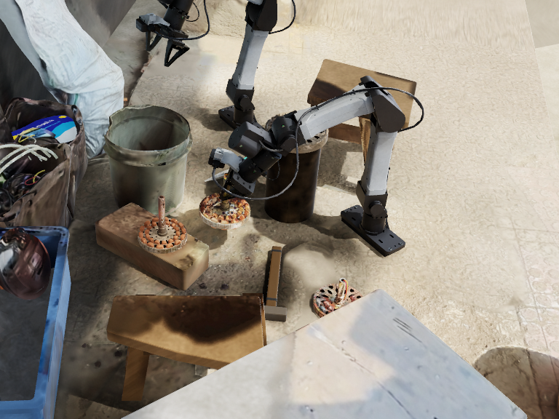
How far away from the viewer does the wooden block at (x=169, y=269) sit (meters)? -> 1.97 m
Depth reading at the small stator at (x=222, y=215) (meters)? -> 2.04 m
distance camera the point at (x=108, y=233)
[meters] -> 2.04 m
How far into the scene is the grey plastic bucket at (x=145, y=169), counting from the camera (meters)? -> 2.06 m
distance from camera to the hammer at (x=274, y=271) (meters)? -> 2.03 m
